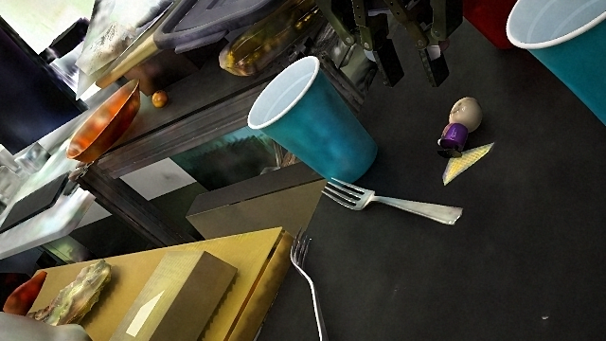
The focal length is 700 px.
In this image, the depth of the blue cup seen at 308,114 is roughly 0.670 meters.
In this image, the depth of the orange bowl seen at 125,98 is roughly 1.301 meters.
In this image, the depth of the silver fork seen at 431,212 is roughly 0.591 meters.
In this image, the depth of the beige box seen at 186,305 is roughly 0.676 meters.
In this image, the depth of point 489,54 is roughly 0.704 meters.
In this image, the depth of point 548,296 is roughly 0.449 meters.
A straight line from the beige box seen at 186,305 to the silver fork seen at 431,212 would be 0.256 meters long.
